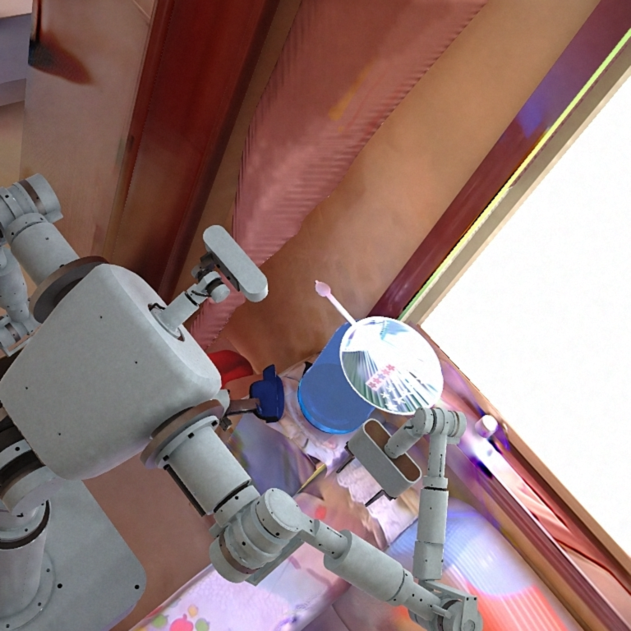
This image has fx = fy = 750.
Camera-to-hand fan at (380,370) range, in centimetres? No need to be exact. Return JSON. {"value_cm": 179}
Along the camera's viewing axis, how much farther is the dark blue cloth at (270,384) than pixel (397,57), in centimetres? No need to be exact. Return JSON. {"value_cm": 55}
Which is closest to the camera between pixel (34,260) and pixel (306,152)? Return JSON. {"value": "pixel (34,260)"}
